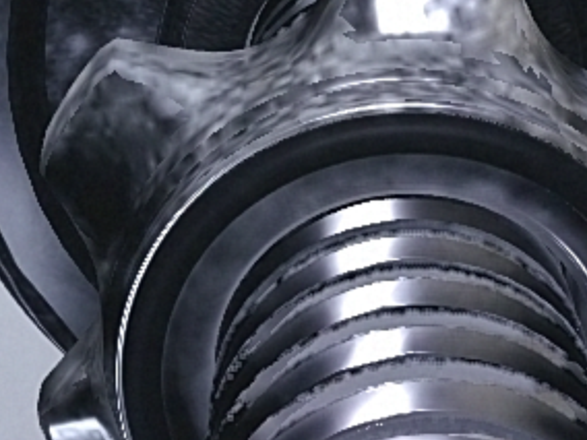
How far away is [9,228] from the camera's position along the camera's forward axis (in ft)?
0.600

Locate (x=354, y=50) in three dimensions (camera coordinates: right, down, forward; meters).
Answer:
(0.004, -0.011, 0.112)

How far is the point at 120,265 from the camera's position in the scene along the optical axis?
0.380ft

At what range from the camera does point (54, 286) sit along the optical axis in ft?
0.606

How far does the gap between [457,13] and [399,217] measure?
0.045 ft

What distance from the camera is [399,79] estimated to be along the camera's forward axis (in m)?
0.110

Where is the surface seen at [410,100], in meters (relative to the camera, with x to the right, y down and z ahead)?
(0.007, -0.007, 0.108)

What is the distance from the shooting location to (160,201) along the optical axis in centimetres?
11.4

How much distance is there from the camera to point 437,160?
0.358 feet

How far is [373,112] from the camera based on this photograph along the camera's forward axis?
0.108 metres

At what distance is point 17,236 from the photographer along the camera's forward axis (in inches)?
7.21
